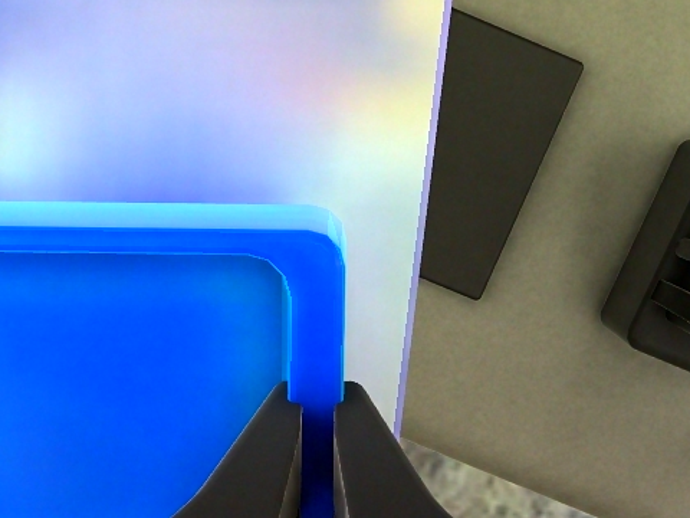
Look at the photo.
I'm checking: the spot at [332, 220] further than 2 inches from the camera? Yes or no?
yes
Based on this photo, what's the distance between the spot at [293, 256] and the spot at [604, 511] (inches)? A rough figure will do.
about 30 inches
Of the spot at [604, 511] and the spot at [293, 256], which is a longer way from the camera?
the spot at [604, 511]
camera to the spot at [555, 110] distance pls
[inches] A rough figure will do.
about 28 inches
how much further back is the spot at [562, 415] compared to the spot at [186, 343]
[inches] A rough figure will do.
about 25 inches
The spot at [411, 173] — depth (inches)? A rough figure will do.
about 7 inches
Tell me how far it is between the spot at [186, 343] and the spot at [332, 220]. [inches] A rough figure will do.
about 1 inch
